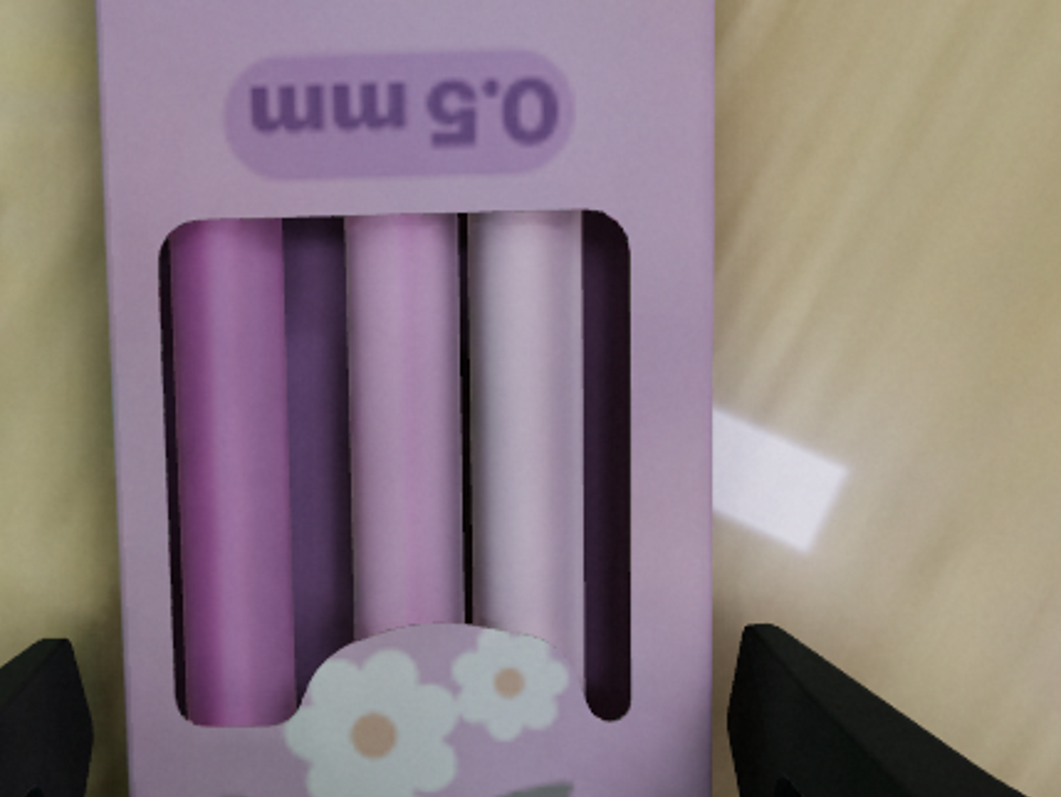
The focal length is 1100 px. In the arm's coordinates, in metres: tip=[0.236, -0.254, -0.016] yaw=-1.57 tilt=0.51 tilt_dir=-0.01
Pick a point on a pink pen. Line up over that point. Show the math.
Pink pen: pixel (406, 394)
Where the gripper would land: (405, 663)
Offset right in the image ≈ 0.001 m
Offset up in the image ≈ 0.029 m
Image right, in the arm's axes = (cos(yaw), sin(yaw)) = (cos(-1.57), sin(-1.57)) = (0.001, -1.000)
Image up, in the arm's axes = (-sin(yaw), cos(yaw)) = (1.000, 0.001)
Move = offset right × image right + offset up × image up = 0.001 × (0.001, -1.000) + 0.029 × (1.000, 0.001) = (0.029, -0.001) m
Goal = tip + move = (0.236, -0.254) + (0.029, -0.001) = (0.265, -0.255) m
Distance to move = √(0.029² + (-0.001)²) = 0.029 m
Lined up before moving (within 0.02 m)? 0.029 ≥ 0.02, so no
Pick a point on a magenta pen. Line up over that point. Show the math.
Magenta pen: pixel (246, 320)
Where the gripper would land: (405, 663)
Offset right in the image ≈ -0.014 m
Offset up in the image ≈ 0.036 m
Image right, in the arm's axes = (cos(yaw), sin(yaw)) = (cos(-1.57), sin(-1.57)) = (0.001, -1.000)
Image up, in the arm's axes = (-sin(yaw), cos(yaw)) = (1.000, 0.001)
Move = offset right × image right + offset up × image up = -0.014 × (0.001, -1.000) + 0.036 × (1.000, 0.001) = (0.036, 0.014) m
Goal = tip + move = (0.236, -0.254) + (0.036, 0.014) = (0.272, -0.240) m
Distance to move = √(0.036² + 0.014²) = 0.039 m
Lined up before moving (within 0.02 m)? 0.039 ≥ 0.02, so no
